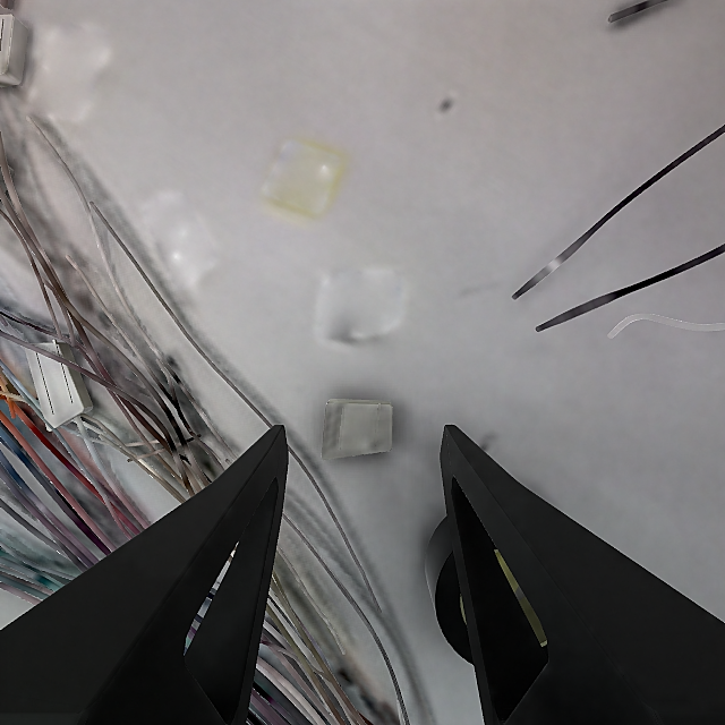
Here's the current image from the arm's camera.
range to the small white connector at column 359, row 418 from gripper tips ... 2.7 centimeters
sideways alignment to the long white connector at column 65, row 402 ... left by 11.4 centimeters
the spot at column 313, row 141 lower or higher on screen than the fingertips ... higher
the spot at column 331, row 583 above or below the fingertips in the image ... below
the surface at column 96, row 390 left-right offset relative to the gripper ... left by 10.6 centimeters
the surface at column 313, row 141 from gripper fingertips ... 11.3 centimeters
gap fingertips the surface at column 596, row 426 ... 10.0 centimeters
